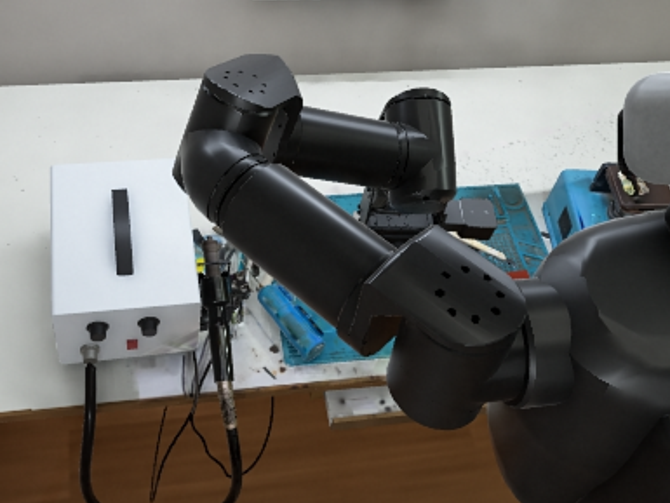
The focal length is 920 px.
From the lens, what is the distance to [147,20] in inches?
58.49

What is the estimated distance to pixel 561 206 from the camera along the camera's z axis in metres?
1.49

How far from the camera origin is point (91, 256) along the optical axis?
1.20 meters

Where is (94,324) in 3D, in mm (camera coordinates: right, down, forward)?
(-307, 93, 1178)

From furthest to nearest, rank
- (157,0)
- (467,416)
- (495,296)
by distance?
(157,0)
(467,416)
(495,296)

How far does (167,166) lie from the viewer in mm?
1310

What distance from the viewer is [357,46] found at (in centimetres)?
162.7

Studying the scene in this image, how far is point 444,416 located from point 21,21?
3.388 feet

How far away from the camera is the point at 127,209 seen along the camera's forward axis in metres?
1.23

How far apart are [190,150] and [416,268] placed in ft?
0.84

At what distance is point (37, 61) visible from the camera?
1513 millimetres

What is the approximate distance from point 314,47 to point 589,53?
543 millimetres

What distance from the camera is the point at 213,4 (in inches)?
58.50

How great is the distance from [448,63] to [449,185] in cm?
76.2

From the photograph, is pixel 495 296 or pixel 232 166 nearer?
pixel 495 296

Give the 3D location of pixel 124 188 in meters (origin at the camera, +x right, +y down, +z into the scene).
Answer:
(-0.293, -0.087, 1.272)
